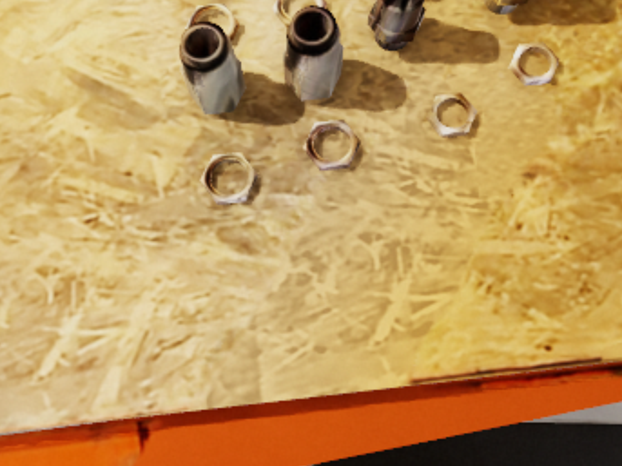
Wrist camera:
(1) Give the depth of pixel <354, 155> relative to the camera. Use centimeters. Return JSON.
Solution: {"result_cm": 30.3}
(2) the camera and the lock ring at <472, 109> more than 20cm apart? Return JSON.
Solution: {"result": true}
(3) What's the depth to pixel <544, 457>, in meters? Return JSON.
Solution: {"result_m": 0.684}
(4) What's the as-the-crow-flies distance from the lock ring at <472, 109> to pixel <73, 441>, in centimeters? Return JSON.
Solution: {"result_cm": 25.9}
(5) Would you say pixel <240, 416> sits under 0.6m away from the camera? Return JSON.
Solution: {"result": true}
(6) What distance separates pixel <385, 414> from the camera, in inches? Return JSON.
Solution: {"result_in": 11.1}
